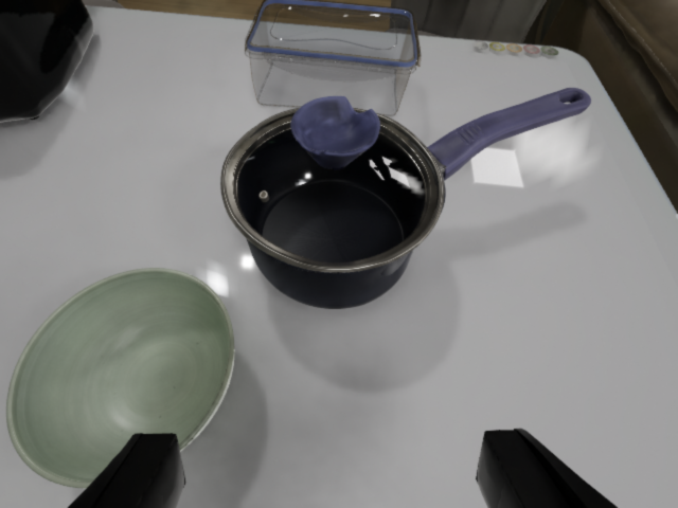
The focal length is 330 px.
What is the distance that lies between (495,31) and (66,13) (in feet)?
3.524

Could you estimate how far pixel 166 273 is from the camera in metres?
0.241

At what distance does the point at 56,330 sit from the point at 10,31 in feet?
1.160

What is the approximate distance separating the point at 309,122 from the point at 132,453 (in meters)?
0.197

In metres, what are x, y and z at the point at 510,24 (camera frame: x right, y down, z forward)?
(0.495, -0.663, 0.956)

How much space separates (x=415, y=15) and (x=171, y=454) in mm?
1334

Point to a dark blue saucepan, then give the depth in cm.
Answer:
(496, 128), 27.6 cm

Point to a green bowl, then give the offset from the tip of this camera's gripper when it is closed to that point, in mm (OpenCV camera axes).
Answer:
[153, 381], offset (-138, 34, 147)

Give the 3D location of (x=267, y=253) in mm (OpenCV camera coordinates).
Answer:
(-46, 0, 213)

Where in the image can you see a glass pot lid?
(296, 162)

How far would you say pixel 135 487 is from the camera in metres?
0.082

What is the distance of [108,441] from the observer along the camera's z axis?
0.220 meters

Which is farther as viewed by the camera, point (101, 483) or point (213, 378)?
point (213, 378)

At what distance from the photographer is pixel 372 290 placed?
0.265m

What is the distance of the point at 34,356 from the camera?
0.695 ft

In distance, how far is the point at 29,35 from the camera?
14.71 inches

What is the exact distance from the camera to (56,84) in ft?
1.333

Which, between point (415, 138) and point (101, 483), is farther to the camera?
point (415, 138)

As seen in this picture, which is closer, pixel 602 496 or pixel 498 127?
pixel 602 496

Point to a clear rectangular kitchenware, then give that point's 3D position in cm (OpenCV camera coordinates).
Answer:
[320, 32], at (-2.2, -26.0, 38.8)

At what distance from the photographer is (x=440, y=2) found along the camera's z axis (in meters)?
1.052
